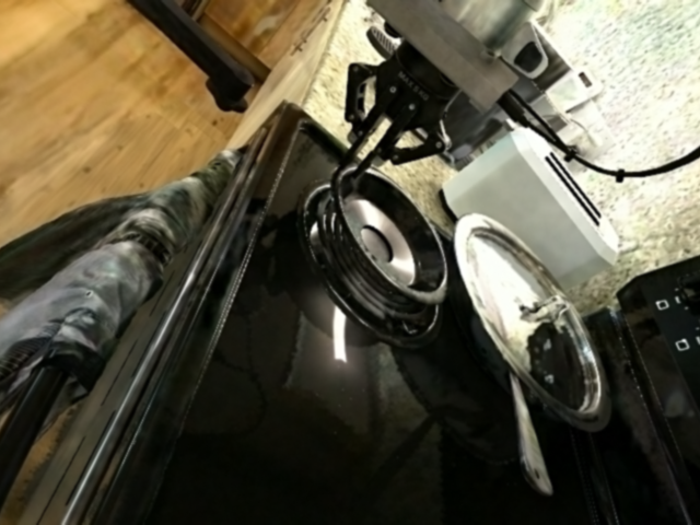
Of the point at <424, 436> and the point at <105, 323>, the one sitting further away is the point at <424, 436>.
Measured point to point, the grey green towel at pixel <9, 284> and the pan lid at pixel <561, 338> are 67.5 centimeters apart.
Looking at the point at <142, 512> and the point at <197, 133>, what sits nearer the lens is the point at <142, 512>.
The distance from the camera to the pan lid at pixel <561, 338> is 69.5 centimeters.
Checking the point at <497, 128> against the grey green towel at pixel <9, 284>, the one with less depth is the grey green towel at pixel <9, 284>.
Along the camera's viewing axis, the drip pan at pixel <373, 218> is 61.8 centimeters out.
Of the point at <226, 293> and the frying pan at pixel <471, 324>, the one farther from the camera is the frying pan at pixel <471, 324>.
